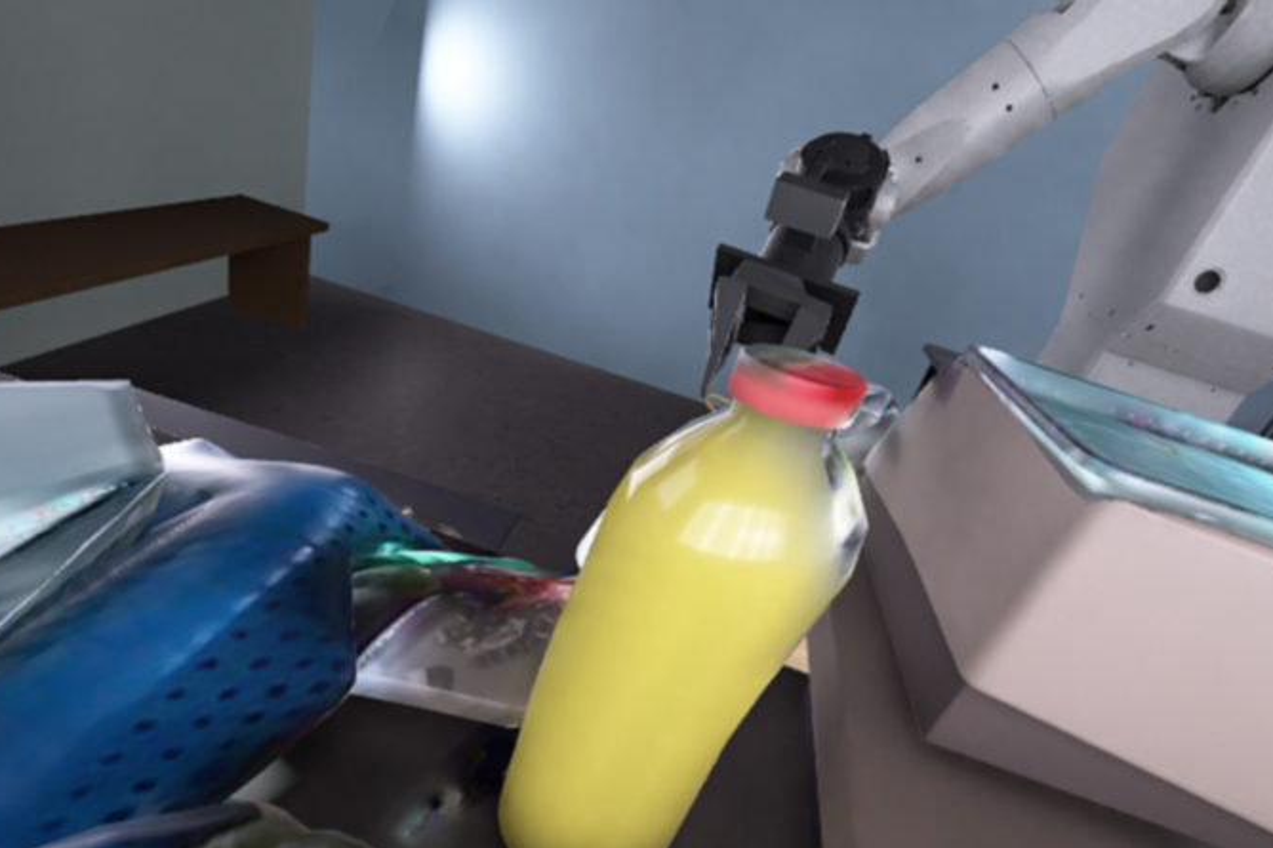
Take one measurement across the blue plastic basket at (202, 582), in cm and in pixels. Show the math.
Real size ≈ 11.6 cm
Opposite edges: (41, 613), (233, 794)
Size in the image = √((233 − 41)² + (794 − 613)²) = 264 px
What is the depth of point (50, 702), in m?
0.28
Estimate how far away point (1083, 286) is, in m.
0.97
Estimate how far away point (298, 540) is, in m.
0.39
